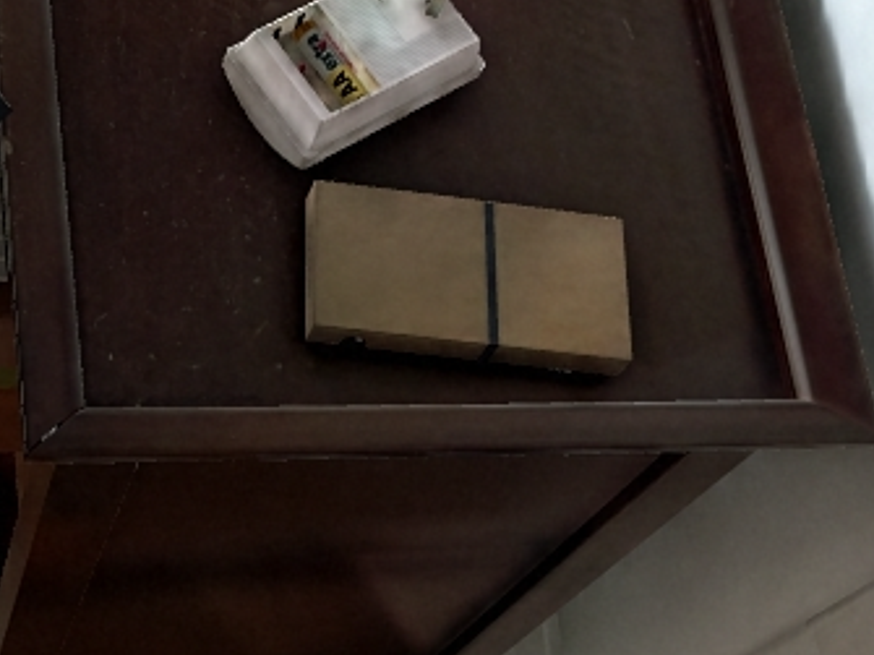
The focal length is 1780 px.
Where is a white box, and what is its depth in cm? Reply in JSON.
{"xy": [405, 32], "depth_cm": 89.5}
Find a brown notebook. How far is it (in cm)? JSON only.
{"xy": [510, 277], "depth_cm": 87.9}
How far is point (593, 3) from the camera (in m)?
0.98
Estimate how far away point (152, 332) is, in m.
0.85
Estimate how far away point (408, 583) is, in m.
1.15
